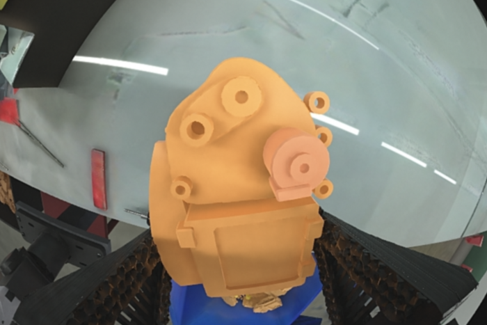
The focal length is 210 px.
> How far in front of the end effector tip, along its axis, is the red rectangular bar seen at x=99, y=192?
Approximately 10.9 cm.
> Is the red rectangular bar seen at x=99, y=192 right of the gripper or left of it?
Left.
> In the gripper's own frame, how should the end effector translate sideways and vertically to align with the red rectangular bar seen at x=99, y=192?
17.6 cm left, then 6.1 cm down.
